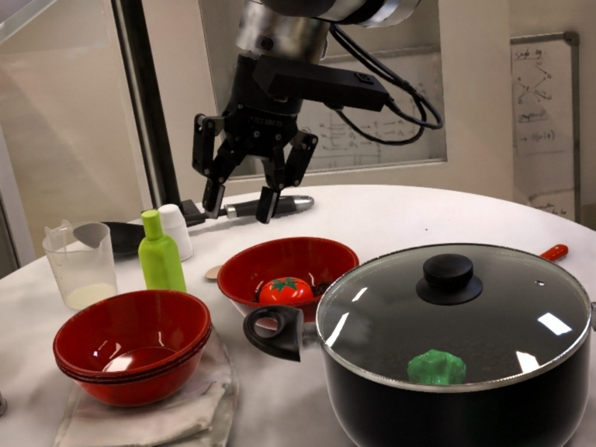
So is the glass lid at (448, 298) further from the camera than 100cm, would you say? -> no
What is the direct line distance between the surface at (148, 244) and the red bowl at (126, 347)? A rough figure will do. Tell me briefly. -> About 13cm.
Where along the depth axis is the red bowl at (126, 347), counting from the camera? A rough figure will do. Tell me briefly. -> Approximately 106cm.
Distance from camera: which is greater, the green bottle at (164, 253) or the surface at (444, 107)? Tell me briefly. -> the surface at (444, 107)
